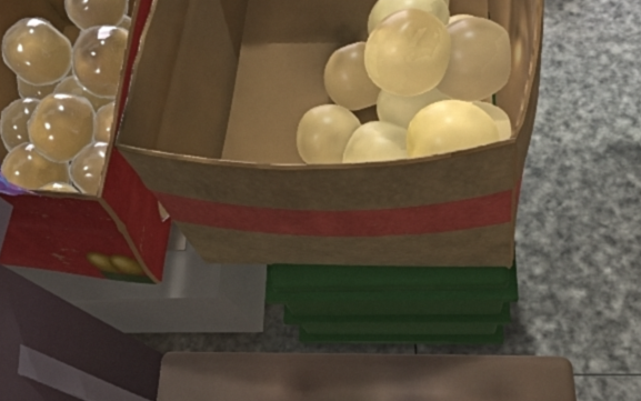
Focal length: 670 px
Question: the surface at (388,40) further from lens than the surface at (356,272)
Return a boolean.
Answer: False

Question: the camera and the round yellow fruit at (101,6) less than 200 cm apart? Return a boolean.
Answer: True

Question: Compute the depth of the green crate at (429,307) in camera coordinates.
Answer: 81.3 cm

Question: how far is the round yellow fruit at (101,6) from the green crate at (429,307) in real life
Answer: 54.7 cm

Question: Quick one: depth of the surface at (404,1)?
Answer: 72.5 cm

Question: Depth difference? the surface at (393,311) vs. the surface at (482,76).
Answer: 17.2 cm

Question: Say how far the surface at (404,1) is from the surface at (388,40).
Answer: 9.8 cm

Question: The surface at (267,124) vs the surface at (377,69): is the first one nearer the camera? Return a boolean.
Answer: False

